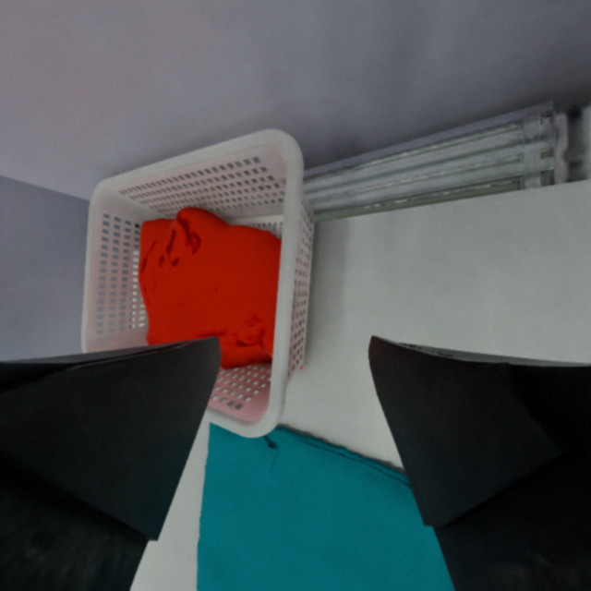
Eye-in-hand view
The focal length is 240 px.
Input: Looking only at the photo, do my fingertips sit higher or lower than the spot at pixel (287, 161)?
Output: lower
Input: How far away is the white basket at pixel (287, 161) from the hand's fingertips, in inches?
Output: 5.9 inches
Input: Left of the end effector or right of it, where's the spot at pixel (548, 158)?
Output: right
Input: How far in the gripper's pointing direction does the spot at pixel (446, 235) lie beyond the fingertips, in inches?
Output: 5.8 inches
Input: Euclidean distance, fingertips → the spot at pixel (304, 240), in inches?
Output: 6.6 inches
